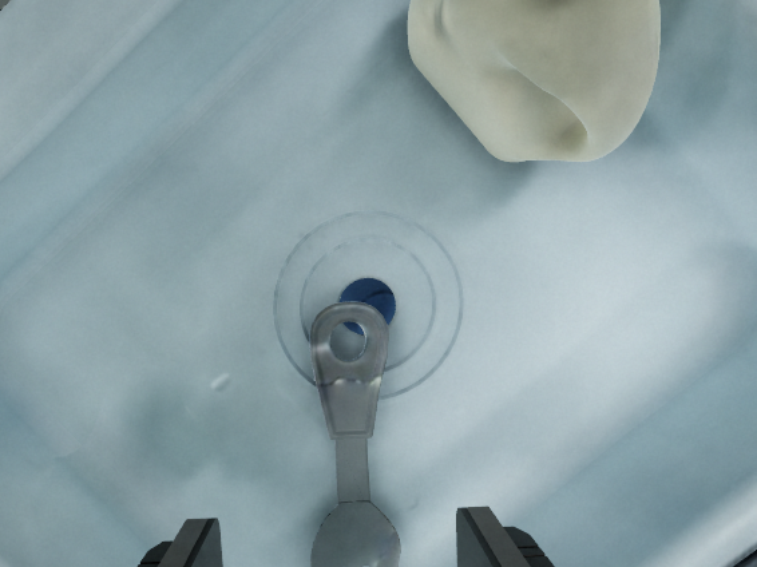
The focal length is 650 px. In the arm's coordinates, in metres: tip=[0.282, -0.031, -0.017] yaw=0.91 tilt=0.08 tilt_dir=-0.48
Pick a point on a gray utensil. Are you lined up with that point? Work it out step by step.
Gray utensil: pixel (351, 395)
Where the gripper would land: (333, 454)
Offset right in the image ≈ 0.007 m
Offset up in the image ≈ 0.021 m
Image right, in the arm's axes = (cos(yaw), sin(yaw)) = (cos(0.91), sin(0.91)) = (0.614, 0.790)
Image up, in the arm's axes = (-sin(yaw), cos(yaw)) = (-0.790, 0.614)
Move = offset right × image right + offset up × image up = 0.007 × (0.614, 0.790) + 0.021 × (-0.790, 0.614) = (-0.012, 0.018) m
Goal = tip + move = (0.282, -0.031) + (-0.012, 0.018) = (0.270, -0.013) m
Distance to move = √((-0.012)² + 0.018²) = 0.022 m
Lined up (within 0.02 m)? 0.022 ≥ 0.02, so no
